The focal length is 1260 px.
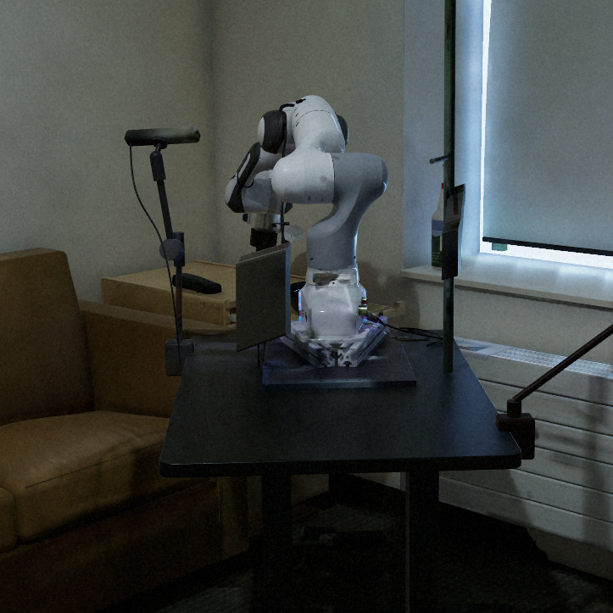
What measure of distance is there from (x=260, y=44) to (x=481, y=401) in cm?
180.5

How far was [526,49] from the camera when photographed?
11.898ft

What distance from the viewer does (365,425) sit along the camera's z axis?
2.28 metres

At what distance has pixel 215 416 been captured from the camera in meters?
2.35

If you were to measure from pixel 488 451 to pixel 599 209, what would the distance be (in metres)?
1.60

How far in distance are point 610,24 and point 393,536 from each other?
5.117 ft

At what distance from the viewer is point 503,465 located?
210.9 cm

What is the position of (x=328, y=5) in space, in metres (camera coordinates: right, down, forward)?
(0.064, -0.870, 3.640)

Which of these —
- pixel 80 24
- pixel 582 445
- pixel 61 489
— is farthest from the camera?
pixel 80 24

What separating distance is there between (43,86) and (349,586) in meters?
1.63

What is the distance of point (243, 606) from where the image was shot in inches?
126.13

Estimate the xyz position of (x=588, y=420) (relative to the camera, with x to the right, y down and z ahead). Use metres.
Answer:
(0.697, 0.283, 3.102)

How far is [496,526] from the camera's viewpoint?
352.0 cm

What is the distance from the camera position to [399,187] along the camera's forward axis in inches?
140.39

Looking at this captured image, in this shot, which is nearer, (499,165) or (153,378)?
(153,378)

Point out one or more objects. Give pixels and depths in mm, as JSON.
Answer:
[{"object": "black elongated case", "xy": [205, 286], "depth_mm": 3530}]

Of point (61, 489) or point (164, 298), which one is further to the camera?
point (164, 298)

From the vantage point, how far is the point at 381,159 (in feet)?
8.97
